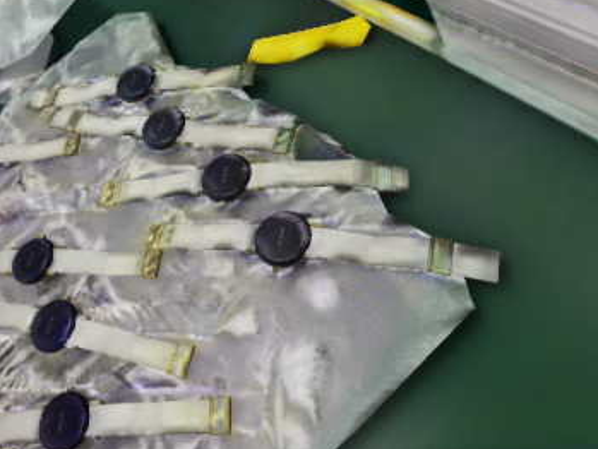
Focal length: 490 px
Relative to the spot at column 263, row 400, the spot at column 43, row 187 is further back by 12.1 cm.
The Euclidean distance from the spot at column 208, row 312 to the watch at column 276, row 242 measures 5.9 cm.
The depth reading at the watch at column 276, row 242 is 28.3 cm.
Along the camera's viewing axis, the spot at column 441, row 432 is 24.0 cm out.
